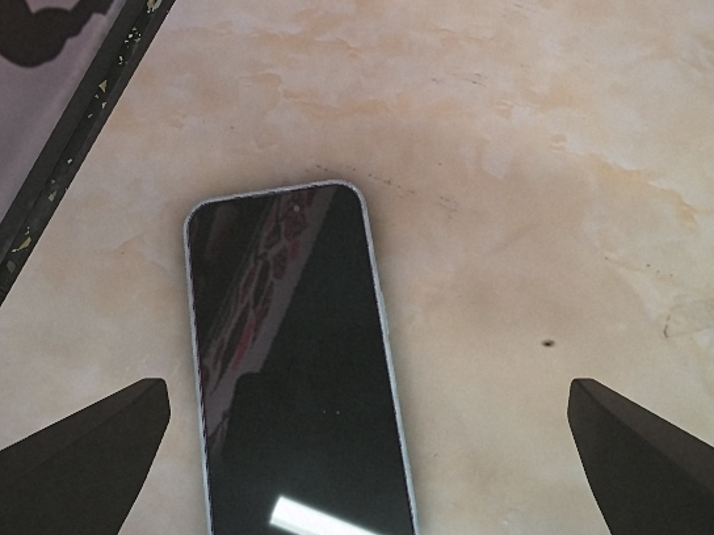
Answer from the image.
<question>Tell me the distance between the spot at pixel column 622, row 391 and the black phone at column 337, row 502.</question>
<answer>About 119 millimetres.</answer>
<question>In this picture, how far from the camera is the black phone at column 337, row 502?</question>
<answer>About 179 millimetres.</answer>
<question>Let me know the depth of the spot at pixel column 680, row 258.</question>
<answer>About 197 millimetres.</answer>
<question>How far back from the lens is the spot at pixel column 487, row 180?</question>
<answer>About 207 millimetres.</answer>
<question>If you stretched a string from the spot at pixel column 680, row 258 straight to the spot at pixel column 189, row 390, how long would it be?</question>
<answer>About 212 millimetres.</answer>
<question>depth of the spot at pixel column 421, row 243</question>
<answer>About 204 millimetres.</answer>
